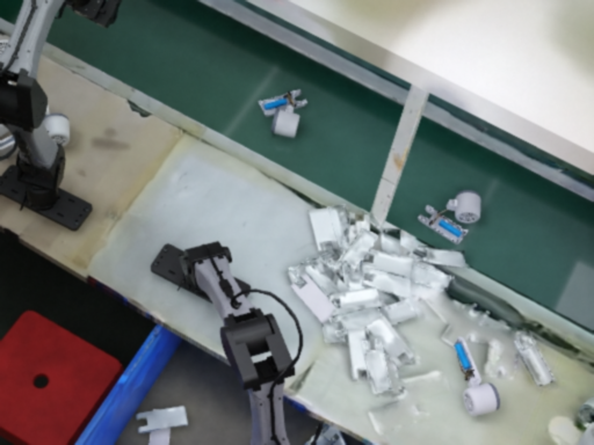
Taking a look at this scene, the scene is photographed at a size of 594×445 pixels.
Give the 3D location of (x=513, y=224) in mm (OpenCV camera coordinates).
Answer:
(473, 4, 2349)

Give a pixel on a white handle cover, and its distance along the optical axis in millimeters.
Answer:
(324, 312), 2132 millimeters

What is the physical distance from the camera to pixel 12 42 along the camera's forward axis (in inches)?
71.07

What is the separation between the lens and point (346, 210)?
2.284m

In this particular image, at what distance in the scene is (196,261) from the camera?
200.1cm

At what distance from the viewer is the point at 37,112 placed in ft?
6.095

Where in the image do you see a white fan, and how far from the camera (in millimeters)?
(462, 204), 2300 millimeters

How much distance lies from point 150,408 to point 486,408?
2.364ft

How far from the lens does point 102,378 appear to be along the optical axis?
7.708 ft

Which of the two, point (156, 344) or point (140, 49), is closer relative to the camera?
point (156, 344)

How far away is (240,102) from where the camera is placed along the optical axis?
243.2 cm

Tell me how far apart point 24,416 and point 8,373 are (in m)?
0.107

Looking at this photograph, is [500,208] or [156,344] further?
[500,208]

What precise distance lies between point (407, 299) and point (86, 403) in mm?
730

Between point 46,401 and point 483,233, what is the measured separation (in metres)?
1.008

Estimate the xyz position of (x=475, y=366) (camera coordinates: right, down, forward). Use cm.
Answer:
(34.6, 28.1, 208.9)

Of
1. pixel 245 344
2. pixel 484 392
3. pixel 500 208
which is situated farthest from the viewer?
pixel 500 208

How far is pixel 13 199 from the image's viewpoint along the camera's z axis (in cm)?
219.5

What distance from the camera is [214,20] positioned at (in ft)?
8.359
